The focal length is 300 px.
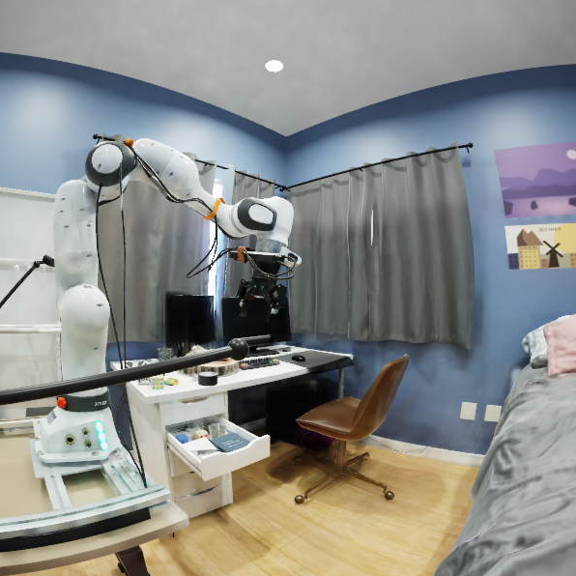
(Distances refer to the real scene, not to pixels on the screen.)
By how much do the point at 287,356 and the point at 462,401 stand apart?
126.9 cm

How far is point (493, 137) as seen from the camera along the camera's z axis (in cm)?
153.9

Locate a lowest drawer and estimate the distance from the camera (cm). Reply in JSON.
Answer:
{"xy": [215, 494], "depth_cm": 130.0}

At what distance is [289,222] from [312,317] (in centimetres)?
171.4

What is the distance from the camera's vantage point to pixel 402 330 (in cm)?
195.8

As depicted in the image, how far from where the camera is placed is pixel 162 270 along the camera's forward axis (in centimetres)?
182.6

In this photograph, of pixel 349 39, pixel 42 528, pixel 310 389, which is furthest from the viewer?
pixel 310 389

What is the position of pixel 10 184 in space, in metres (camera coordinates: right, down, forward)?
(-1.623, -0.611, 1.158)

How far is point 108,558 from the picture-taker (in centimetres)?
76.9

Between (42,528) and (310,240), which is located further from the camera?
(310,240)

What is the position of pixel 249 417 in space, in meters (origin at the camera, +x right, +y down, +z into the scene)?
(-0.321, 1.101, 2.401)

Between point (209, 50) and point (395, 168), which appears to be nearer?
point (209, 50)

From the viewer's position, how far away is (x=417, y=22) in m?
1.188

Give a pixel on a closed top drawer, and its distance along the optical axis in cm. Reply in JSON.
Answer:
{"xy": [185, 408], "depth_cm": 123.0}

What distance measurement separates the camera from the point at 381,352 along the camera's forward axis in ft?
6.905

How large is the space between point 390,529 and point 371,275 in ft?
5.185

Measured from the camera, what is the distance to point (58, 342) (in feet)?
3.972

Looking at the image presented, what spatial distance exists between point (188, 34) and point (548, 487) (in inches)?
97.34

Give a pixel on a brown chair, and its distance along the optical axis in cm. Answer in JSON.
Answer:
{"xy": [341, 412], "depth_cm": 170.6}

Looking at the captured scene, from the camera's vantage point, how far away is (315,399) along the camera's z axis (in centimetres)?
228.3
